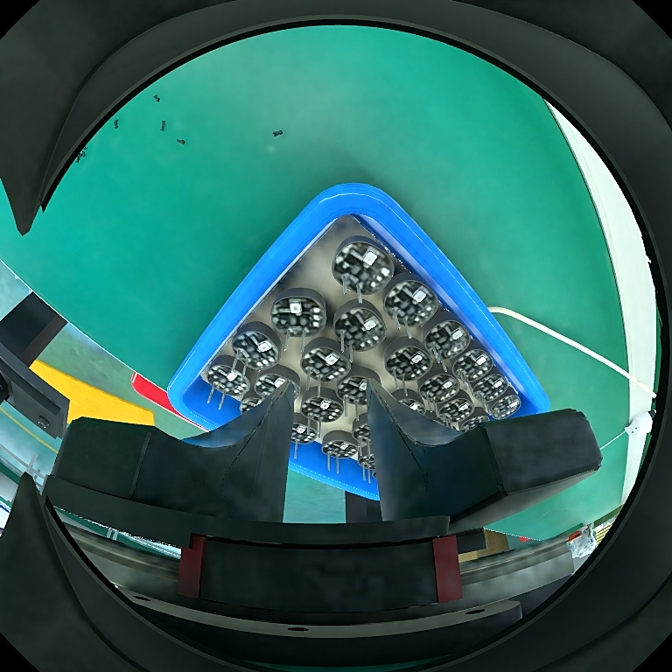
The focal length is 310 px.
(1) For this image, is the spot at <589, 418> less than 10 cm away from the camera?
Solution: No.
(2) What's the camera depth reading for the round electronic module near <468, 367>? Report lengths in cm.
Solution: 17.3 cm.
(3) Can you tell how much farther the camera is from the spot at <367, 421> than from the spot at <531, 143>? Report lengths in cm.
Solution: 9.6 cm.
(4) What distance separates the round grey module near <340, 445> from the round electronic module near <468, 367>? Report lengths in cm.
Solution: 10.8 cm.
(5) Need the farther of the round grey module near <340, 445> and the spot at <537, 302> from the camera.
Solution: The round grey module near <340, 445>.
